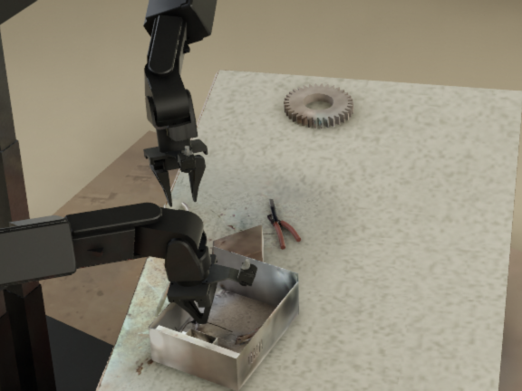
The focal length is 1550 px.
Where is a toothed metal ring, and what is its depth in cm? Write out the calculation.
Pixel: (346, 107)
Opposite edges: (283, 105), (353, 105)
Size in pixels = 353 - 283 = 70 px
Real size ~ 13.7 cm
Distance = focal length * real size / size in pixels = 1550 * 13.7 / 70 = 303.4 cm
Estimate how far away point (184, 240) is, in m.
2.390
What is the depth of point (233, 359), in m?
2.397
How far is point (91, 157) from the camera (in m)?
4.367
